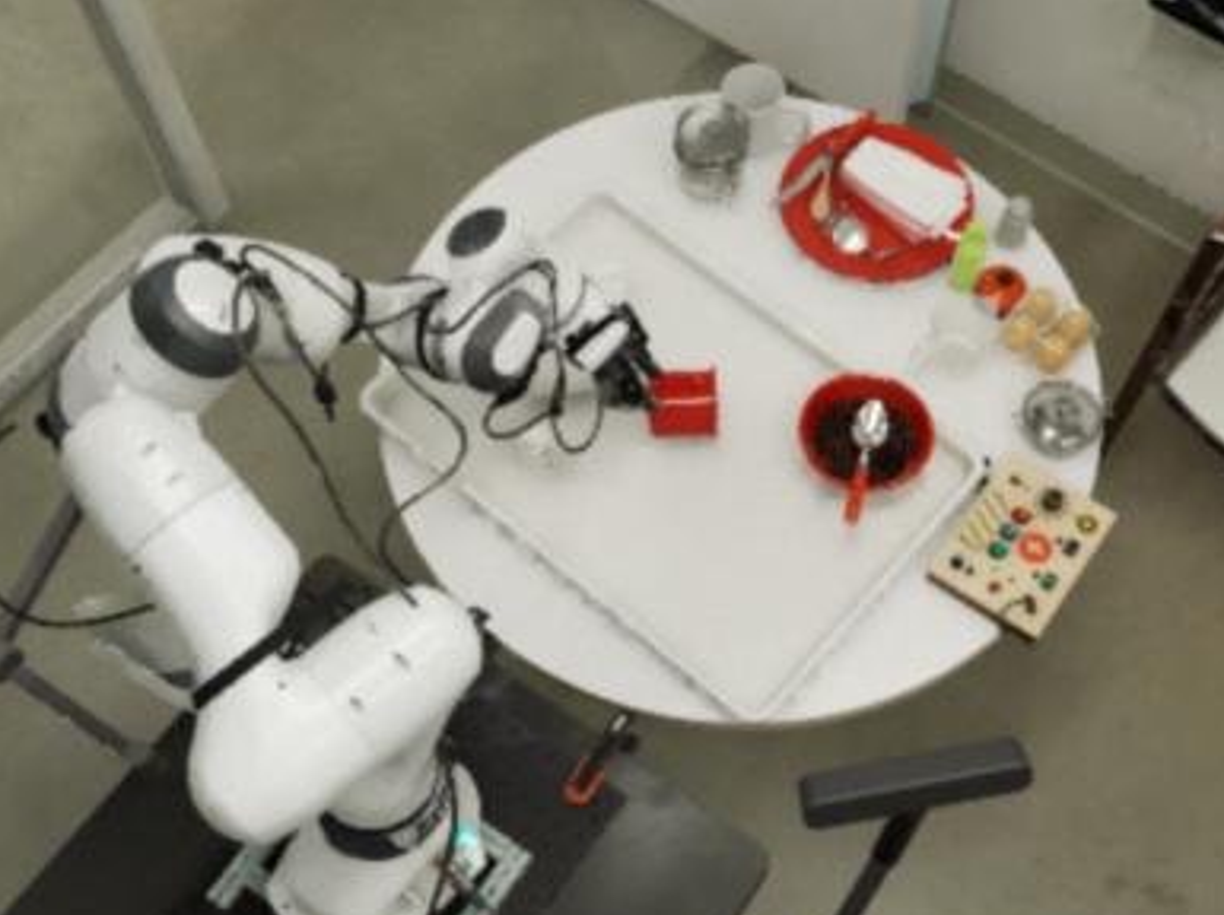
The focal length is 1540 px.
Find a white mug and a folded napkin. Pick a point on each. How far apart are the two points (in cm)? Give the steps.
White mug: pixel (761, 87), depth ~ 205.6 cm
Folded napkin: pixel (907, 192), depth ~ 201.6 cm
Offset in the image plane ~ 24.2 cm
Depth offset = 205.6 - 201.6 = 4.0 cm
Total distance = sqrt(offset in the image plane**2 + depth offset**2) = sqrt(24.2**2 + 4.0**2) = 24.5 cm
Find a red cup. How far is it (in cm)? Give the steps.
Position in the image: (691, 420)
Edge pixels: (683, 372), (683, 437)
Apparent size = 437 - 372 = 65 px
Real size ~ 7.7 cm
Depth = focal length * real size / apparent size = 1540 * 7.7 / 65 = 182.4 cm
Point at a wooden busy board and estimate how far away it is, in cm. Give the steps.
Position in the image: (1041, 535)
Edge pixels: (966, 514), (1074, 584)
Apparent size = sqrt((1074 - 966)**2 + (584 - 514)**2) = 129 px
Real size ~ 15.0 cm
Depth = focal length * real size / apparent size = 1540 * 15.0 / 129 = 179.1 cm
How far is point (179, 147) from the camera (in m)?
2.685
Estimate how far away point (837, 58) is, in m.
2.916
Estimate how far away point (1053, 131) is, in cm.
292.0
